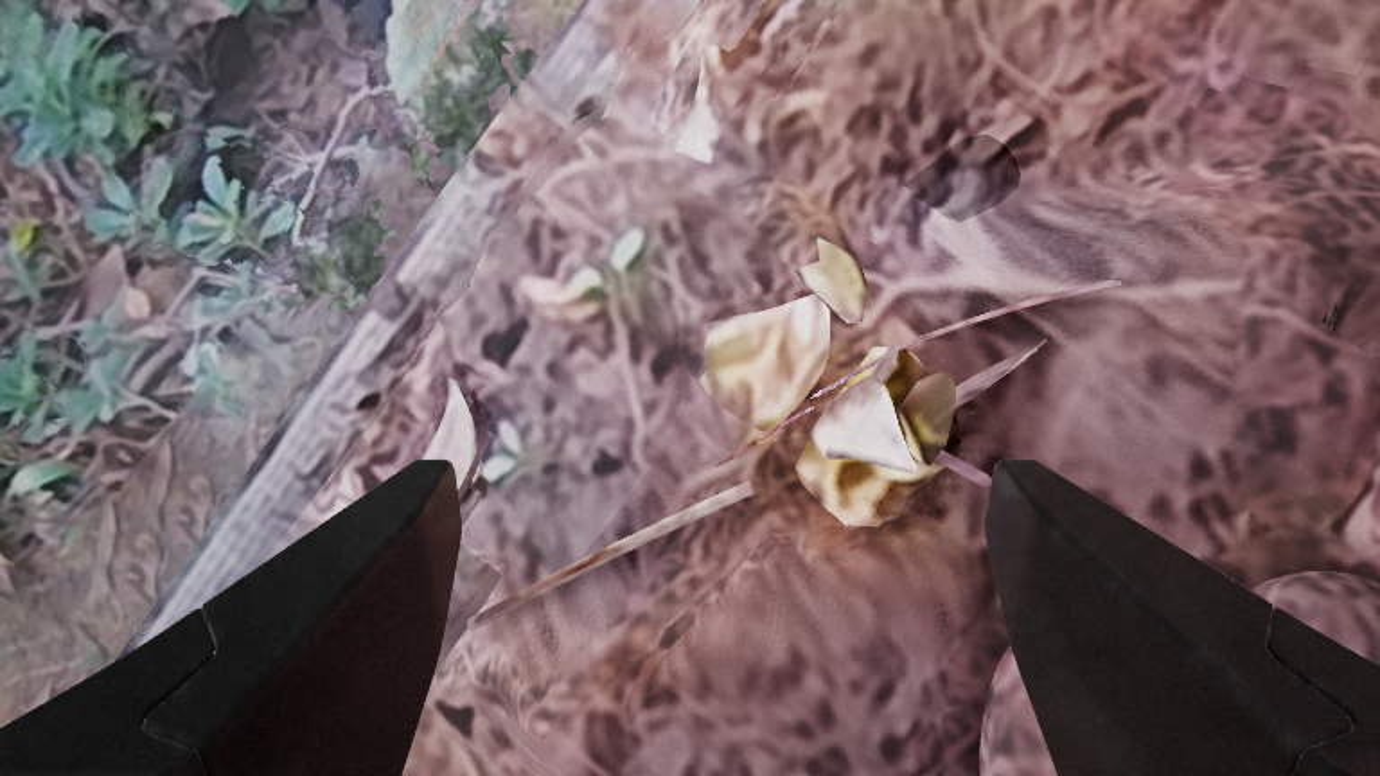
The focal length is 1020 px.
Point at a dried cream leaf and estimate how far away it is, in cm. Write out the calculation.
Pixel: (764, 385)
Edges: (702, 385), (828, 352)
Span in the image = √((828 - 702)² + (385 - 352)²) = 130 px
Physical span ≈ 3.3 cm
Depth = focal length · physical span / span in the image = 1020 · 3.3 / 130 = 25.9 cm
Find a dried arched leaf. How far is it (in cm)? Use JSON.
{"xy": [714, 85], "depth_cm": 27.9}
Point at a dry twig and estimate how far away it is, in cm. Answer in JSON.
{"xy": [617, 550], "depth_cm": 24.9}
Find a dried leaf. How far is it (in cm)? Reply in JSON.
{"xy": [850, 286], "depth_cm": 25.1}
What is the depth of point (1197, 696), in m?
0.07
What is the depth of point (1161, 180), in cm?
23.1
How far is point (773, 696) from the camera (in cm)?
19.9
